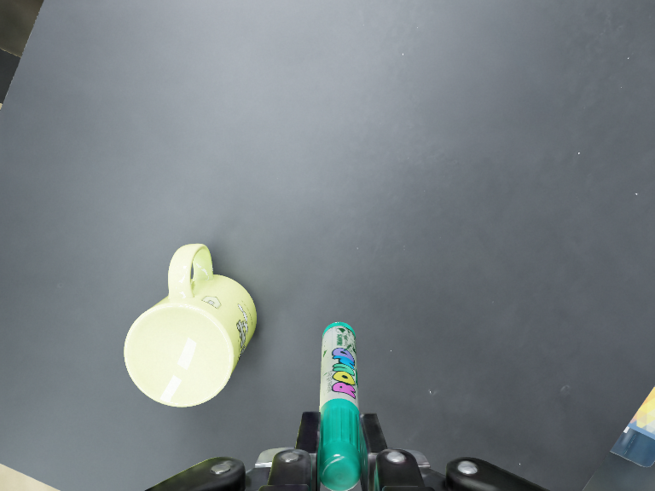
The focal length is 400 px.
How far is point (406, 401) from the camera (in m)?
0.412
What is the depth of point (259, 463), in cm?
11.9
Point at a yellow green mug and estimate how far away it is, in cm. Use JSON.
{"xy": [214, 326], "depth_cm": 30.2}
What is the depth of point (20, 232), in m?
0.387
